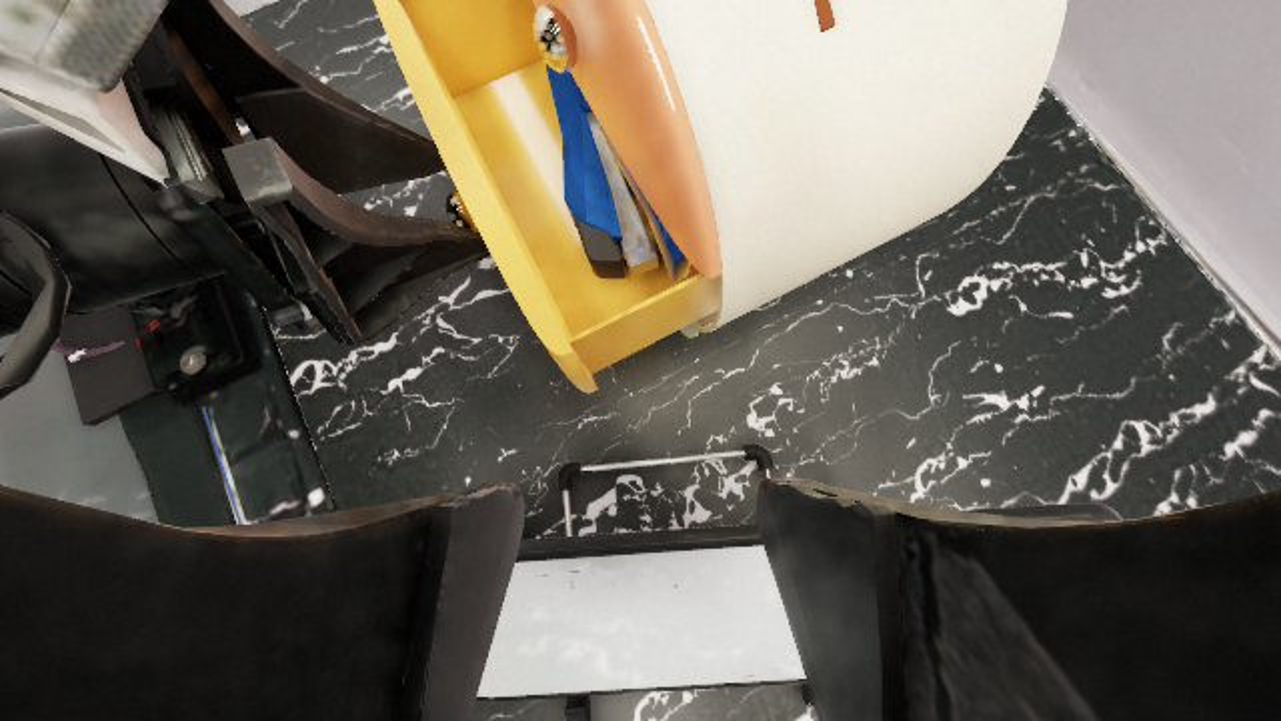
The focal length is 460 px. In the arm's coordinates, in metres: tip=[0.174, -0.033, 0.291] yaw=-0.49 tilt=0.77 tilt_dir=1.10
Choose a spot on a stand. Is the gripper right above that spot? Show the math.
Stand: pixel (763, 453)
Spot straight below the gripper: (646, 459)
Error right in the image ≈ 0.087 m
Error up in the image ≈ 0.005 m
Image right, in the arm's axes = (cos(yaw), sin(yaw)) = (cos(-0.49), sin(-0.49)) = (0.882, -0.471)
Image up, in the arm's axes = (-sin(yaw), cos(yaw)) = (0.471, 0.882)
Move = error right × image right + error up × image up = 0.087 × (0.882, -0.471) + 0.005 × (0.471, 0.882) = (0.079, -0.037) m
Goal = tip + move = (0.174, -0.033) + (0.079, -0.037) = (0.253, -0.070) m
Distance to move = √(0.079² + (-0.037)²) = 0.087 m
Lined up (within 0.02 m)? 0.087 ≥ 0.02, so no
